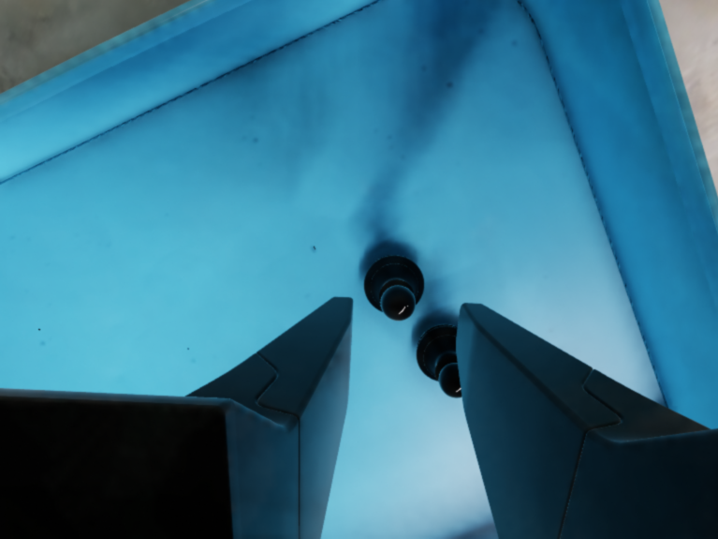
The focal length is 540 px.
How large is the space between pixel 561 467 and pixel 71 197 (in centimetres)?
13.3

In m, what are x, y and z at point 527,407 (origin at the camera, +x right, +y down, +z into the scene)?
(0.023, 0.019, 0.073)

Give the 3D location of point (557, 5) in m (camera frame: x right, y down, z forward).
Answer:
(0.042, -0.056, 0.115)

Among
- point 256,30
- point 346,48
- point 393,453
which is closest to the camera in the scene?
point 256,30

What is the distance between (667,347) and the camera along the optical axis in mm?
136

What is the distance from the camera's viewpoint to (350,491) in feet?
0.531

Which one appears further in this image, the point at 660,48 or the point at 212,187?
the point at 212,187

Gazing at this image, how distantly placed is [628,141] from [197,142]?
0.100 meters

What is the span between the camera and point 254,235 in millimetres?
144

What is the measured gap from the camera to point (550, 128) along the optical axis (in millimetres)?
138

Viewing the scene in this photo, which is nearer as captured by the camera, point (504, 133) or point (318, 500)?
point (318, 500)

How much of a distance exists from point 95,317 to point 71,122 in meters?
0.056

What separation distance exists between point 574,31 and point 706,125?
0.054 metres

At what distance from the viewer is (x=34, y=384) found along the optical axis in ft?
0.507

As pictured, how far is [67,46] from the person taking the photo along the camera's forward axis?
0.137 meters

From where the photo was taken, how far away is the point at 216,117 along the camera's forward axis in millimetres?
138

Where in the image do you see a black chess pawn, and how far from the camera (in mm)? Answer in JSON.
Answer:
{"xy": [383, 280], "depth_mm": 137}

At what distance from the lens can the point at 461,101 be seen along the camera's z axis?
0.136 metres
